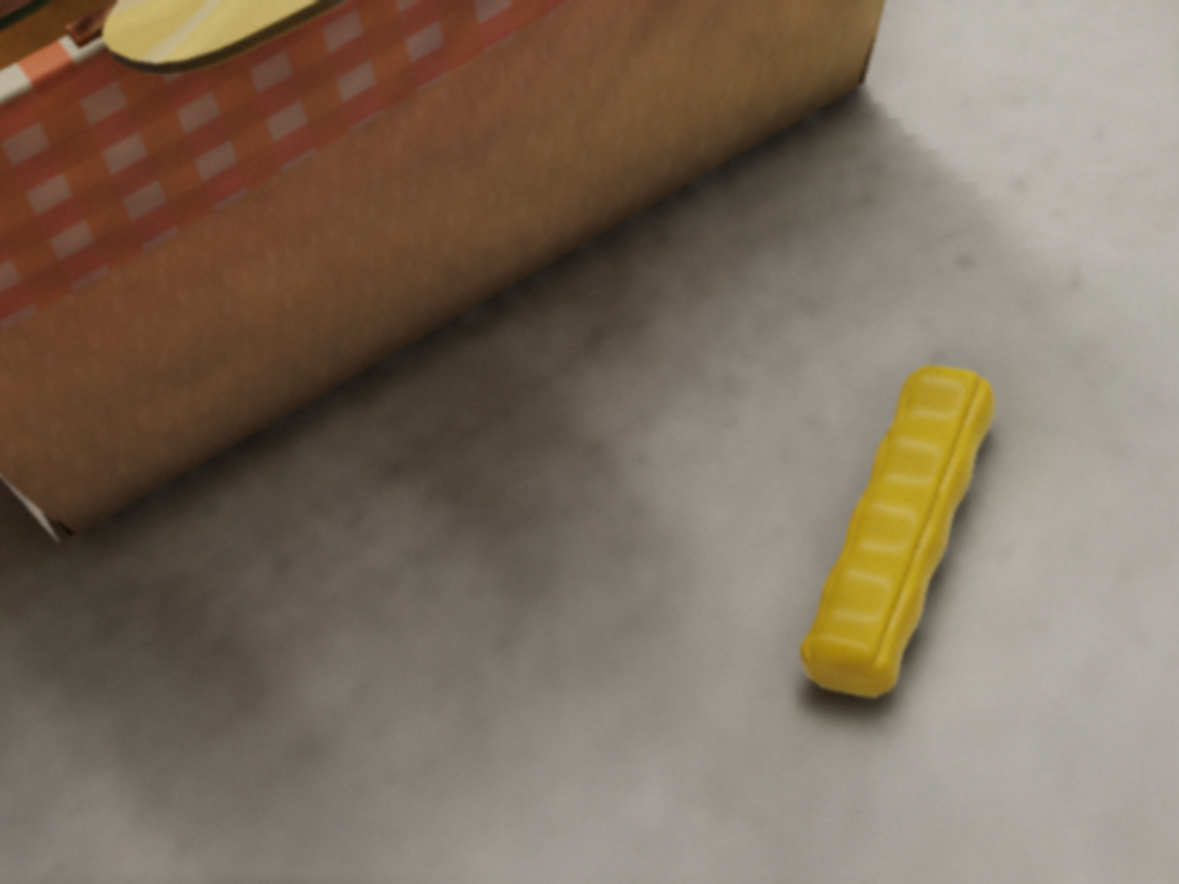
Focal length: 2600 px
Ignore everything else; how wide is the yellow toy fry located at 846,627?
1.3 centimeters
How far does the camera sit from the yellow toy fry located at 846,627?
34.5 centimeters
